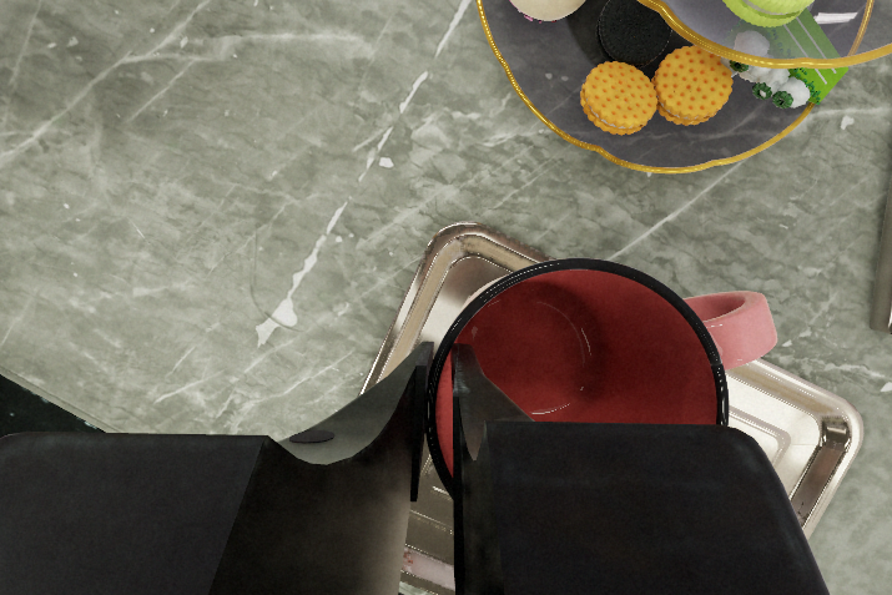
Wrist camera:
The straight-line distance between the gripper tips and the orange cookie located at column 620, row 95 is 9 inches.
